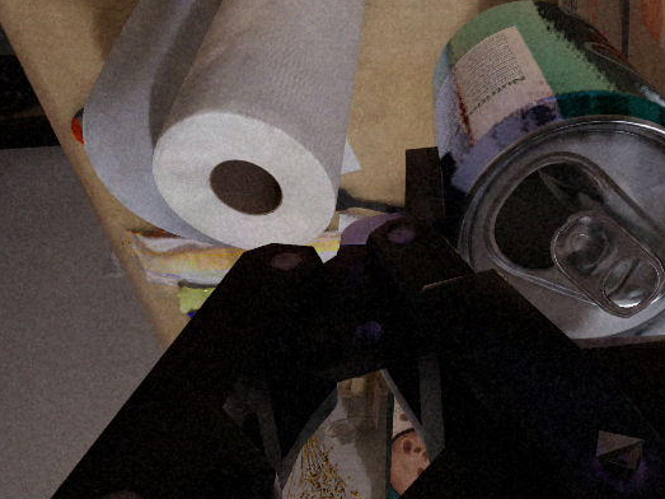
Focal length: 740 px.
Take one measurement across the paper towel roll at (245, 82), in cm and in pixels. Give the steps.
Actual span ≈ 15.6 cm
Edge pixels: (111, 48), (349, 109)
Apparent span = √((349 - 111)² + (109 - 48)²) = 246 px
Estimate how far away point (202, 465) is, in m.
0.077
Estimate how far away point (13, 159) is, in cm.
163.5
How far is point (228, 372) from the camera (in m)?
0.091
